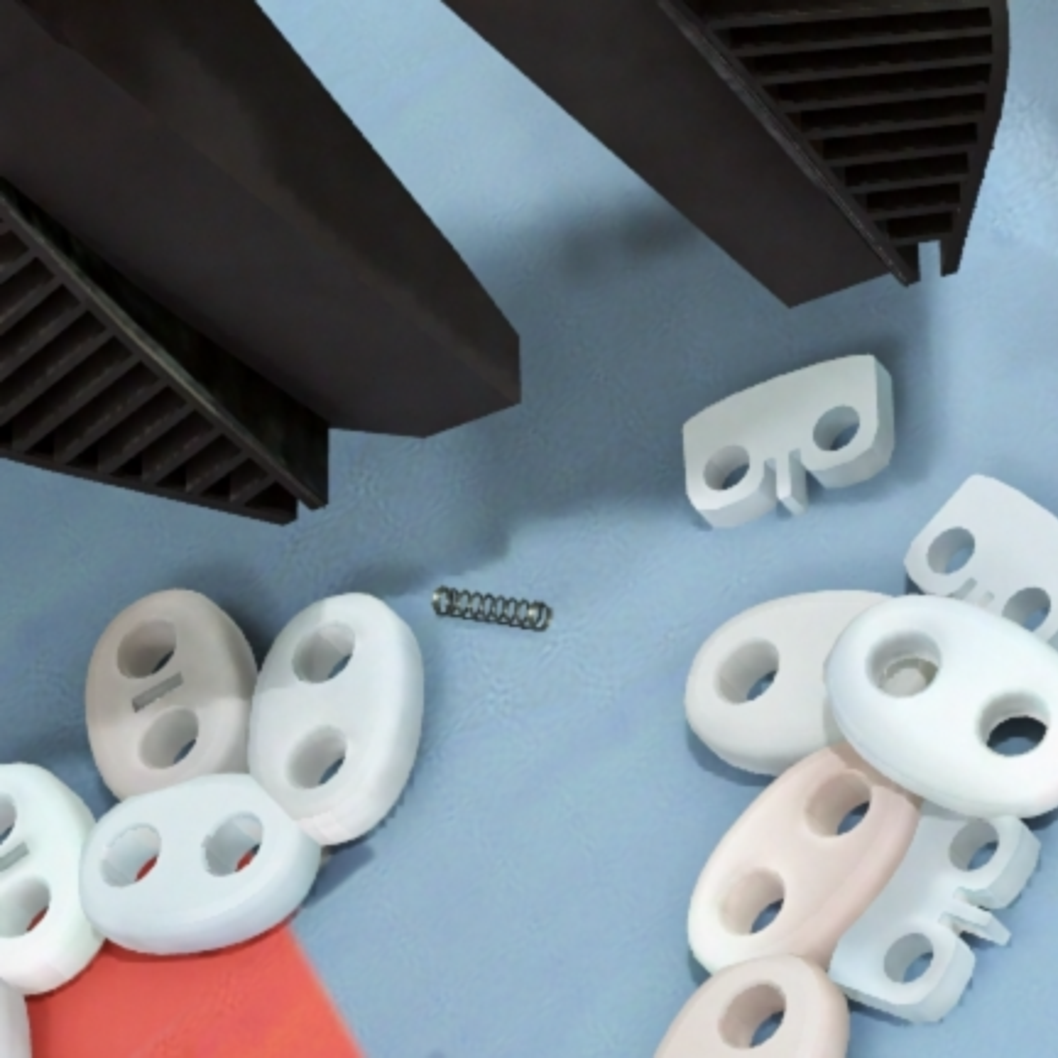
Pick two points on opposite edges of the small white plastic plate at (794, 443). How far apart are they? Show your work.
Actual size ≈ 1.8 cm
Endpoints: (685, 478), (893, 413)
Size in pixels = √((893 - 685)² + (478 - 413)²) = 218 px
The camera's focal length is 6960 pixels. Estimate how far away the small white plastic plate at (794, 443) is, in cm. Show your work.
Distance = focal length · actual size / size in pixels = 6960 · 1.8 / 218 = 57.5 cm
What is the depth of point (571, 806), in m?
0.564
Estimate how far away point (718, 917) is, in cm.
54.4
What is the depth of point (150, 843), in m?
0.581
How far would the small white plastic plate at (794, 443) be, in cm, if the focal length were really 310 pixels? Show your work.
Distance = focal length · actual size / size in pixels = 310 · 1.8 / 218 = 2.6 cm
